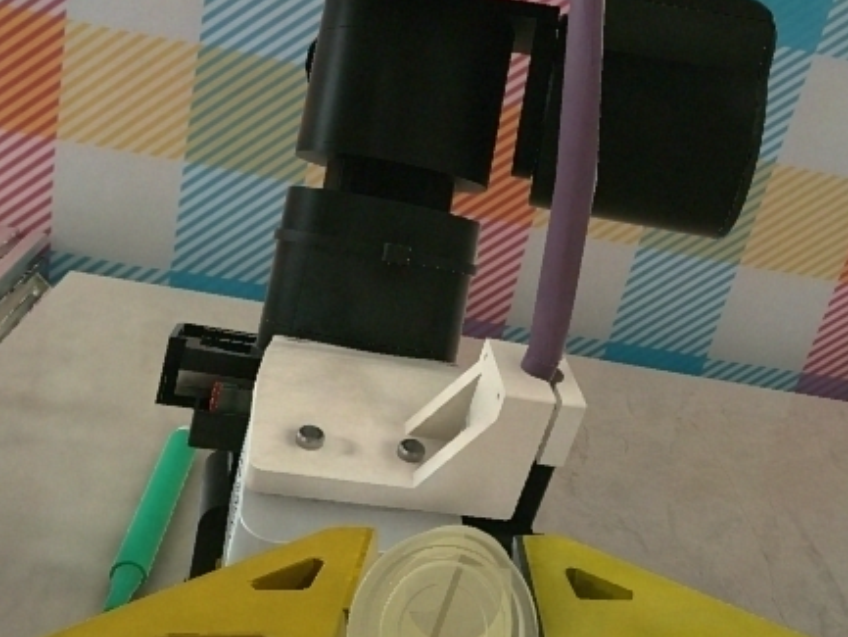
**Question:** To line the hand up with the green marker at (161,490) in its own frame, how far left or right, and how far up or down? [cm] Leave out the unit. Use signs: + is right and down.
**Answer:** [-14.6, 21.1]

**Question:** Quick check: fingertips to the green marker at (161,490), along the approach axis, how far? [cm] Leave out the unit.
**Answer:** 24.5

